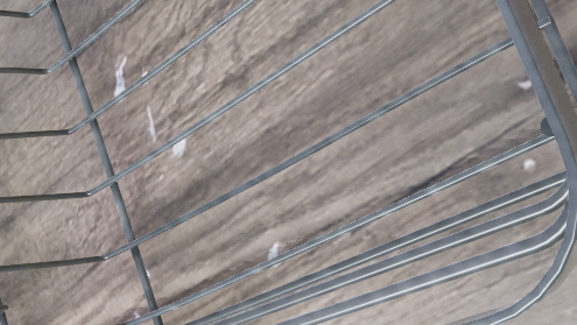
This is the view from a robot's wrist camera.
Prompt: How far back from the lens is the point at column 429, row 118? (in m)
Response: Approx. 0.270 m

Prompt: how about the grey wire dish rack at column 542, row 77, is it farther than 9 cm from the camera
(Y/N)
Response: Y

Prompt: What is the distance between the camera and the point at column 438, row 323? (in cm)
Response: Approx. 27.3 cm

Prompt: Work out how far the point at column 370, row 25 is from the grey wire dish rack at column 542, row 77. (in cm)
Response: Approx. 15.3 cm

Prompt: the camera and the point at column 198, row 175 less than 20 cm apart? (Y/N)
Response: N

